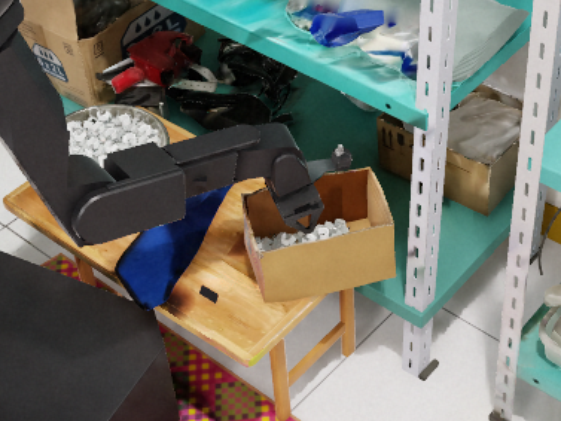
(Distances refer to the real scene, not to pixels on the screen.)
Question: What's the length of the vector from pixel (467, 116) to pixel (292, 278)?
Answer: Roughly 0.56 m

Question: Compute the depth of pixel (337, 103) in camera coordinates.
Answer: Roughly 2.45 m

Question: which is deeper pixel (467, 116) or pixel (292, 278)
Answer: Pixel (467, 116)

